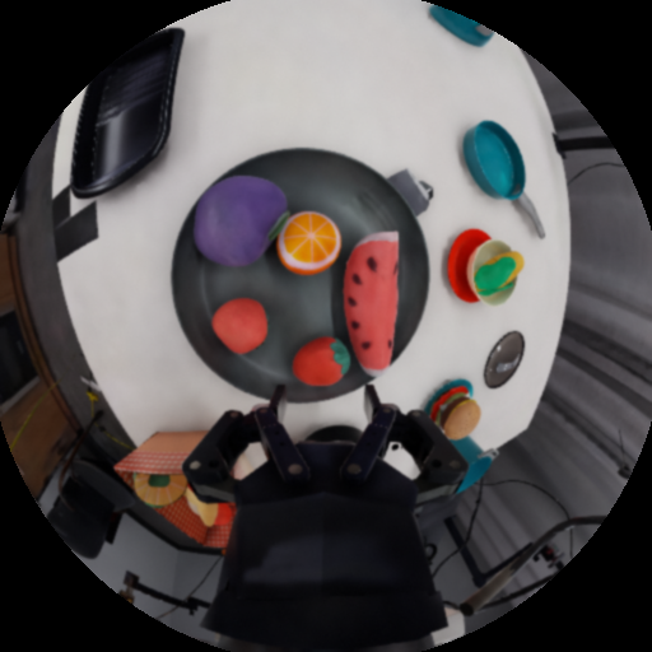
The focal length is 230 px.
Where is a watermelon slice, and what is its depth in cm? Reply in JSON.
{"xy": [369, 269], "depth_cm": 18.6}
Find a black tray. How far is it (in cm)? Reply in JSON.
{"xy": [136, 152], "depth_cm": 14.7}
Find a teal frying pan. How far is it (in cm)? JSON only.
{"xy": [485, 152], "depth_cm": 20.3}
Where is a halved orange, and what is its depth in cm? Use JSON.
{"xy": [299, 237], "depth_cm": 17.5}
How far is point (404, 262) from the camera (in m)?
0.231
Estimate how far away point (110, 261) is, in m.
0.186
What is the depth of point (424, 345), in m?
0.286
